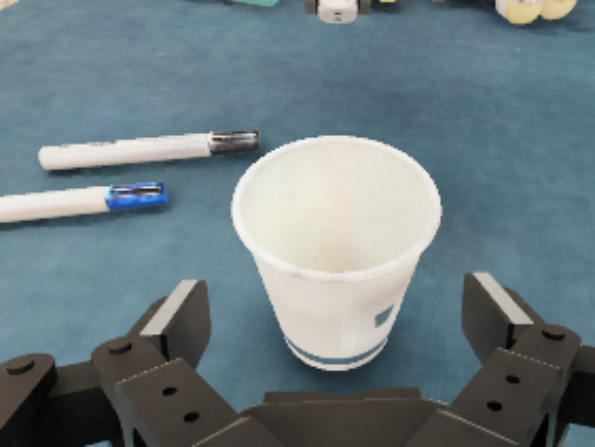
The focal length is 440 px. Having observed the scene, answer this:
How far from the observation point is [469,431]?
0.063 m

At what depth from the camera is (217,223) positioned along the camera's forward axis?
0.276 metres

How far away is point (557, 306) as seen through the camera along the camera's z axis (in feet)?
0.714

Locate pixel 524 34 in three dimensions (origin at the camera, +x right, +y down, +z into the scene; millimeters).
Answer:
(238, -197, 438)

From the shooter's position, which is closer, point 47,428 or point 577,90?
point 47,428

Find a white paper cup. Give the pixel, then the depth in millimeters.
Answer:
(335,208), 210 millimeters

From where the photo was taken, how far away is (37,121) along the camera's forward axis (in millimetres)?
364

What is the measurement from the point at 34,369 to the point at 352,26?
1.482ft

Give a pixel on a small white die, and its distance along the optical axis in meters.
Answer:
[344,3], 0.197 meters

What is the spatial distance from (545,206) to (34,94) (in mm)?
404

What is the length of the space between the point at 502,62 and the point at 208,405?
1.396ft

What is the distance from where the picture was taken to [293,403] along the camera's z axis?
8.5cm

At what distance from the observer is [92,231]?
277mm

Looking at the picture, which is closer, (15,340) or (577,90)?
(15,340)

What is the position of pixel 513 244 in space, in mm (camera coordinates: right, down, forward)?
(128, 12, 248)

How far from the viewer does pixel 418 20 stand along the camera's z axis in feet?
1.548

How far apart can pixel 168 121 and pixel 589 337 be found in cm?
31.5

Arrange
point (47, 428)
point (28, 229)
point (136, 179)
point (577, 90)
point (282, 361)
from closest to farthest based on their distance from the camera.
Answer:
1. point (47, 428)
2. point (282, 361)
3. point (28, 229)
4. point (136, 179)
5. point (577, 90)

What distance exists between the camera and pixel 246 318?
0.747 ft
